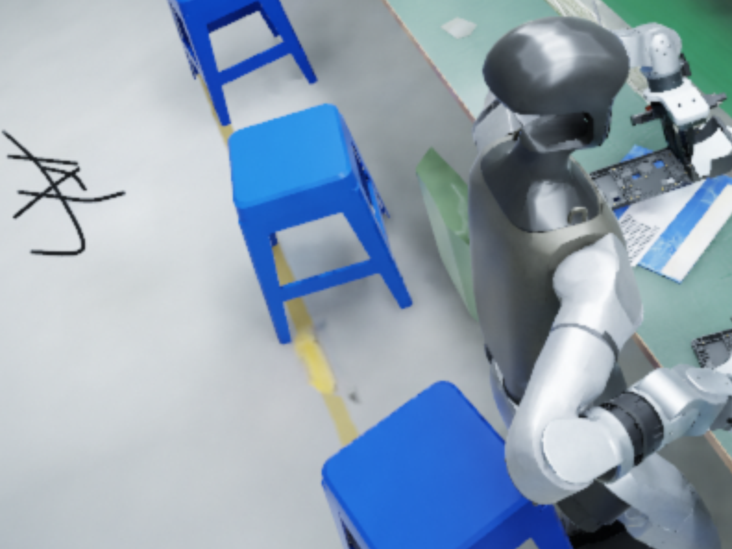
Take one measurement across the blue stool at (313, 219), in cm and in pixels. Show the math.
Real size ≈ 41.7 cm
Endpoints: (282, 116), (334, 286)
Size in pixels = √((334 − 282)² + (286 − 116)²) = 178 px
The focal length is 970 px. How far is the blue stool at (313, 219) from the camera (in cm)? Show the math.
Distance from the camera = focal length × real size ÷ size in pixels = 970 × 41.7 ÷ 178 = 227.2 cm
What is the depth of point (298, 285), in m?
2.254
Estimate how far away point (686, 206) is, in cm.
142.0
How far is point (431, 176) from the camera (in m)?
2.166
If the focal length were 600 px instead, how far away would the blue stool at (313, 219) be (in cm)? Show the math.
Distance from the camera = focal length × real size ÷ size in pixels = 600 × 41.7 ÷ 178 = 140.6 cm
